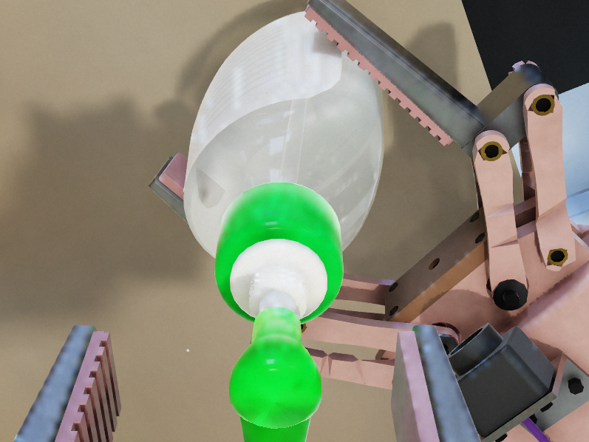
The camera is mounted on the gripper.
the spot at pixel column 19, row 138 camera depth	33 centimetres
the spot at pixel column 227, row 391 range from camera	41 centimetres
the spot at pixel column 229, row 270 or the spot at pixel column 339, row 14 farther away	The spot at pixel column 339, row 14
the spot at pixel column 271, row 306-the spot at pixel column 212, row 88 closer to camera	The spot at pixel column 271, row 306
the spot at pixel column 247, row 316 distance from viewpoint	17 centimetres
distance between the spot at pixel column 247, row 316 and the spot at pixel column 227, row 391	26 centimetres
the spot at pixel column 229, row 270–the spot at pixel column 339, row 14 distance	8 centimetres
